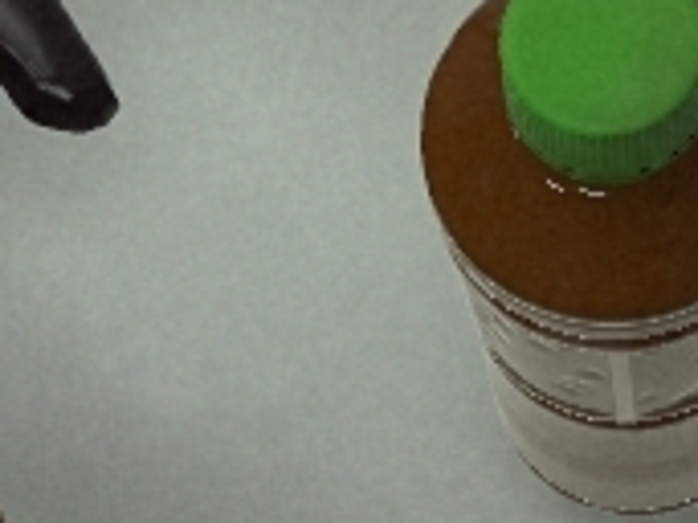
[INFO] distance camera to the bottle at <675, 283> (centimetres): 40
[INFO] camera range to the point at <512, 255> (centimetres): 40
[INFO] foreground pick, the point at <528, 63> vs the point at <75, 177>: point at <528, 63>
[INFO] depth of the point at <222, 386> (centimetres): 58
[INFO] est. distance the bottle at <675, 283> to the point at <75, 177> (centimetres): 23
[INFO] the point at <426, 496> distance to camera (centimetres): 57
[INFO] viewer distance to the point at <349, 422> (centimetres): 58
